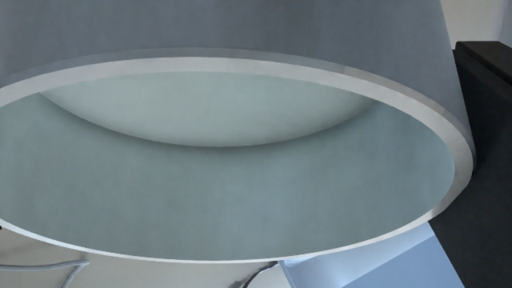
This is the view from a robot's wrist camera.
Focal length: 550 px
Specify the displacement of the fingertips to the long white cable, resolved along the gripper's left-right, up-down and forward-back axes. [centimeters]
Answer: 11.4 cm left, 16.7 cm down and 19.2 cm forward.
